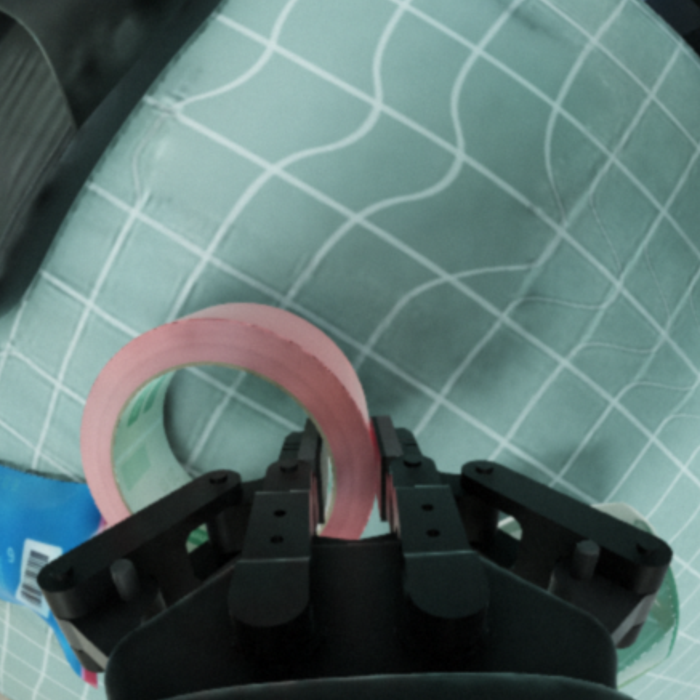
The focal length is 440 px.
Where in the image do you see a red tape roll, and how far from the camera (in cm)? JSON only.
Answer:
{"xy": [117, 418], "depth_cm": 12.6}

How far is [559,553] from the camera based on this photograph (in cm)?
8.1

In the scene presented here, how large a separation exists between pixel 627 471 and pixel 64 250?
0.987 feet

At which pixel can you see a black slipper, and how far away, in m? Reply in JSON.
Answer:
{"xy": [40, 104], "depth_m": 0.139}

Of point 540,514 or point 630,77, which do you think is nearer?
point 540,514

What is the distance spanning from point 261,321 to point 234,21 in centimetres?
13.8

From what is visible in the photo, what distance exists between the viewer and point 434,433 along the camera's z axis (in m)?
0.191

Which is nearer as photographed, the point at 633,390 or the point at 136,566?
the point at 136,566

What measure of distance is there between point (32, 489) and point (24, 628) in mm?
160

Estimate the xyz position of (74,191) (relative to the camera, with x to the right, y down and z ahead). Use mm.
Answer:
(-117, -70, 157)

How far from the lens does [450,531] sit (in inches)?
2.93

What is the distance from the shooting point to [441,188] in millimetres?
170

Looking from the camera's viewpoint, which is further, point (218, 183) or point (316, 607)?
point (218, 183)

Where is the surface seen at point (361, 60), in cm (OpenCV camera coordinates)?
(0.4, -12.1, 15.8)

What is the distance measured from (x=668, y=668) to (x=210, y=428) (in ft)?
1.406

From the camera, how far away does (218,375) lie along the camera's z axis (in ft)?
0.604

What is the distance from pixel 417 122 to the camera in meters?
0.164

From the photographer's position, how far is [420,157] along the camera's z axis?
0.167 m

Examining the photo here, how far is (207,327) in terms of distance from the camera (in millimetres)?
122
